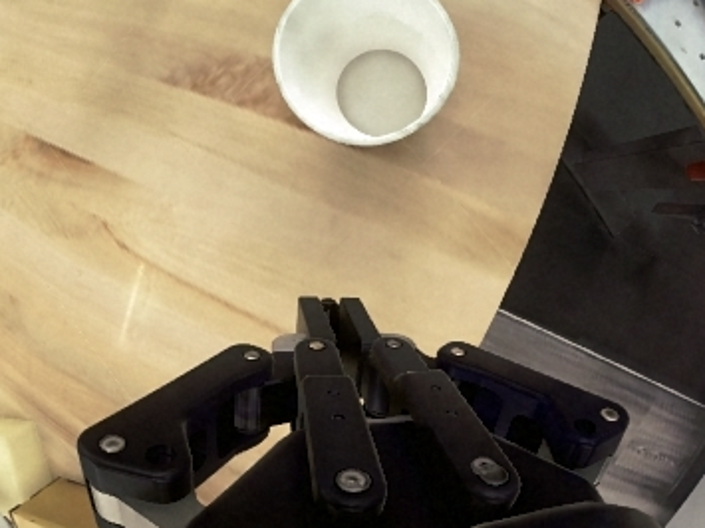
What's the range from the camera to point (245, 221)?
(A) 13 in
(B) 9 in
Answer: A
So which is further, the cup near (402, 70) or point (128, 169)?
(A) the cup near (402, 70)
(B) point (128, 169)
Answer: B
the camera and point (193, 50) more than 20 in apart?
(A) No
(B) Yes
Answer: A
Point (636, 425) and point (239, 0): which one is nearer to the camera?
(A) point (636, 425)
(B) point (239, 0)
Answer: B
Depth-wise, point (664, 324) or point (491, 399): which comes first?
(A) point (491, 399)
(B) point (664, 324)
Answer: A
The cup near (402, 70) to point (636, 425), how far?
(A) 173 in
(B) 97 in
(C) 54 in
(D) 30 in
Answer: C
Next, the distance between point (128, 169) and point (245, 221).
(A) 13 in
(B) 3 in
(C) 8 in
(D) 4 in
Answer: D
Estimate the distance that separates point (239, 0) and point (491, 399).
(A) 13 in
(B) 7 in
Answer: A
